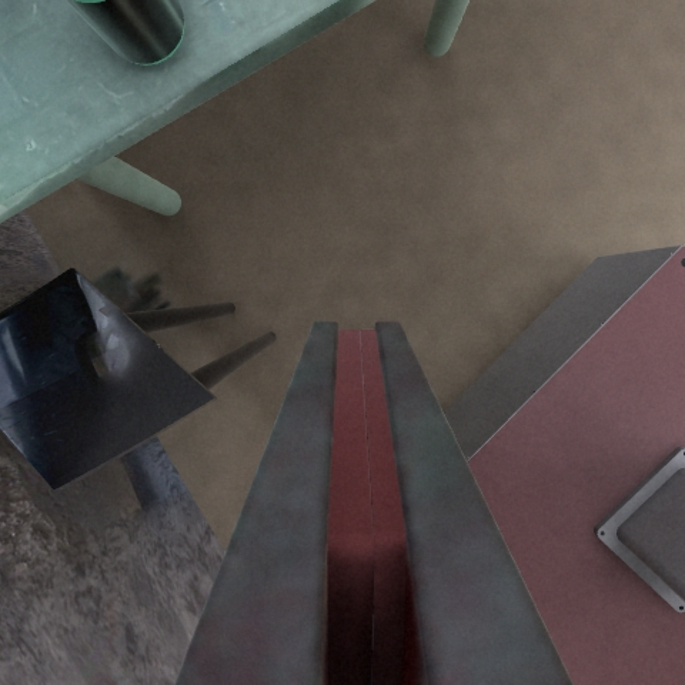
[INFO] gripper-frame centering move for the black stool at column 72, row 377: Left by 21.7 cm / down by 13.7 cm.
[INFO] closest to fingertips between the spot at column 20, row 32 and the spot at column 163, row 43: The spot at column 163, row 43.
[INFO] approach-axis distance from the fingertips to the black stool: 31.7 cm.
